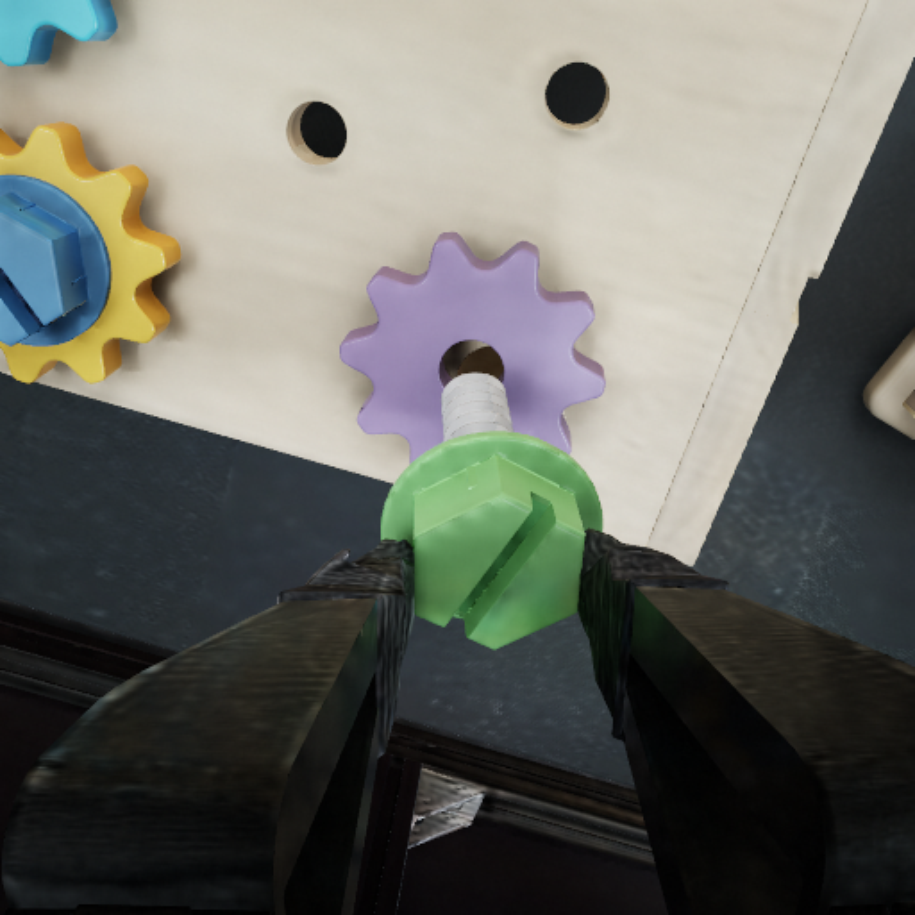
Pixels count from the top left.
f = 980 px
Query: Would you need to slide right to line up with the yellow gear at <129, 267>?
Result: no
Query: Would you need to slide right to line up with the purple gear at <419, 308>?
Result: no
